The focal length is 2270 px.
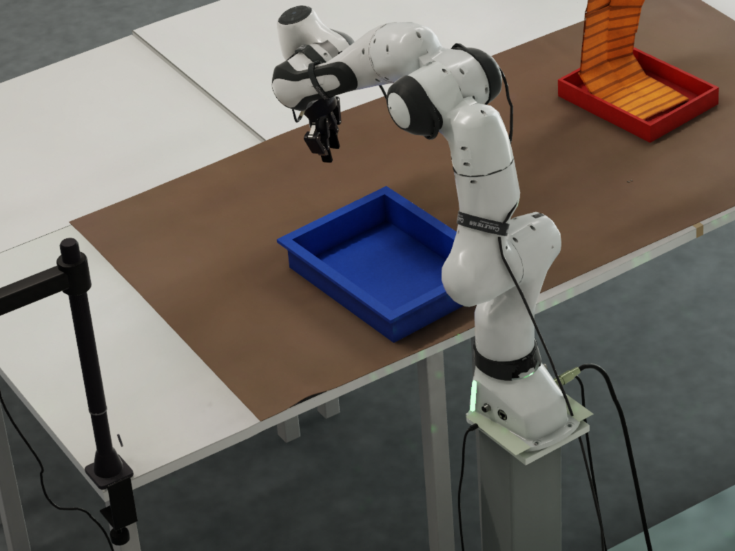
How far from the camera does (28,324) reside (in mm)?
4473

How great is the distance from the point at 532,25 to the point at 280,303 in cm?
117.8

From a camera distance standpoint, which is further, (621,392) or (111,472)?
(621,392)

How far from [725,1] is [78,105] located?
152.9 cm

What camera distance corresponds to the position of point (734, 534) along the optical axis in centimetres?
493.9

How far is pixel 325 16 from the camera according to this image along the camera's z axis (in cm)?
538.7

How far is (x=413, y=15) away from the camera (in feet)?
17.598

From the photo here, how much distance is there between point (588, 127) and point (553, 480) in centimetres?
91.3

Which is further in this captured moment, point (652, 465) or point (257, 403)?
point (652, 465)

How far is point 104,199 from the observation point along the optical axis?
4818mm

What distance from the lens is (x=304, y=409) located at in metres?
4.231

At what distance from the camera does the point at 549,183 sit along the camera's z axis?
15.589 ft

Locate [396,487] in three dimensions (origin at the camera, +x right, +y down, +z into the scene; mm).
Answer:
(66, 480, 5140)

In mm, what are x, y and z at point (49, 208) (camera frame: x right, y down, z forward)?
(-672, -142, 4805)

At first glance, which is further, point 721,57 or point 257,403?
point 721,57

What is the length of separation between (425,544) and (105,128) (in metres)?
1.162

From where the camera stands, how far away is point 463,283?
13.281 ft
